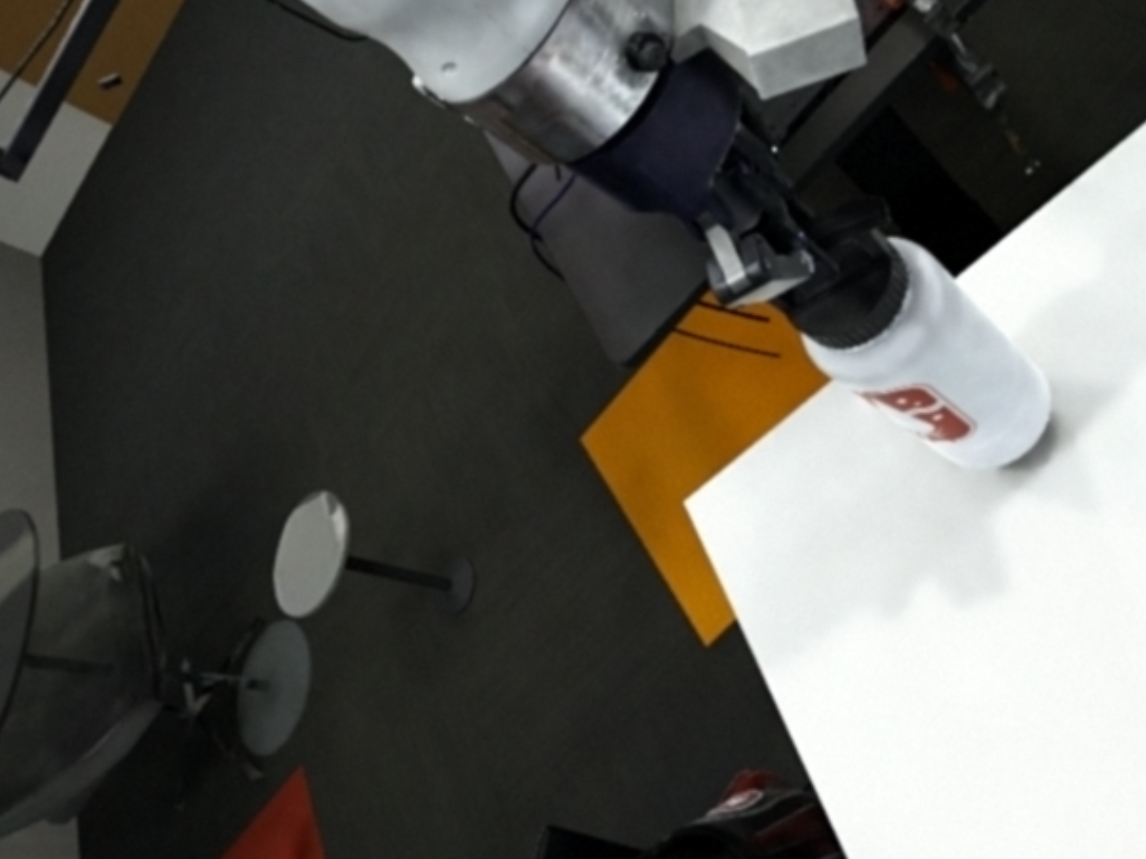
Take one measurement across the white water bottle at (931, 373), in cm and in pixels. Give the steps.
Actual span ≈ 8.7 cm
Opposite edges: (891, 419), (986, 312)
Span in pixels = √((986 − 891)² + (419 − 312)²) = 143 px
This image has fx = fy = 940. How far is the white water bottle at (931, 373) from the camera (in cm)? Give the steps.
Depth = focal length × actual span ÷ span in pixels = 940 × 8.7 ÷ 143 = 57.2 cm
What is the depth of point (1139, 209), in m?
0.706
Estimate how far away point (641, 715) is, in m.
1.812
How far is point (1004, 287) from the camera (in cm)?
76.0
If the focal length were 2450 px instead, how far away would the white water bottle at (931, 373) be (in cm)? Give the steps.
Depth = focal length × actual span ÷ span in pixels = 2450 × 8.7 ÷ 143 = 149.1 cm
